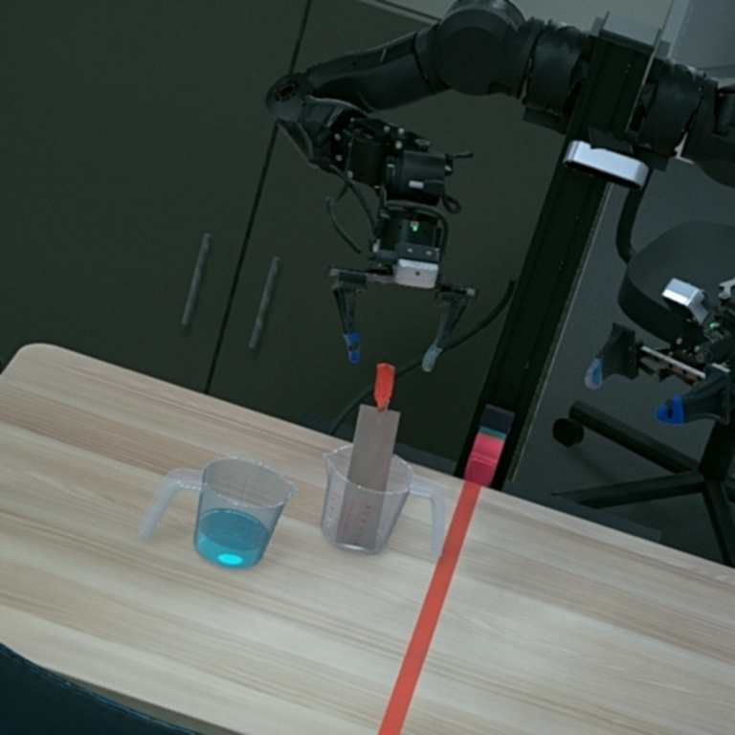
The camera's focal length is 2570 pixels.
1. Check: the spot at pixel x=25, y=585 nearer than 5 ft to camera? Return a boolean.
False
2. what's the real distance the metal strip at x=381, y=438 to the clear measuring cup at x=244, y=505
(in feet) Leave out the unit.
0.7
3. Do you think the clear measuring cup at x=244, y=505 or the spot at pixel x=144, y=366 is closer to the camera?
clear measuring cup at x=244, y=505
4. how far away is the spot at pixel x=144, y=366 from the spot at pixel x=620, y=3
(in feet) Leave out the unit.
2.8
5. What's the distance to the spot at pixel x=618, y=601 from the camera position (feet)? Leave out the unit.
9.1
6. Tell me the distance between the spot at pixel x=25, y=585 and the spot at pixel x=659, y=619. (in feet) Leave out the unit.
2.3
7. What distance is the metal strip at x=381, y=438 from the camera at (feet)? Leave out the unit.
9.0
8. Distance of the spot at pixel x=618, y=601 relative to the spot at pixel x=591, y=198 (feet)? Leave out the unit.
1.4
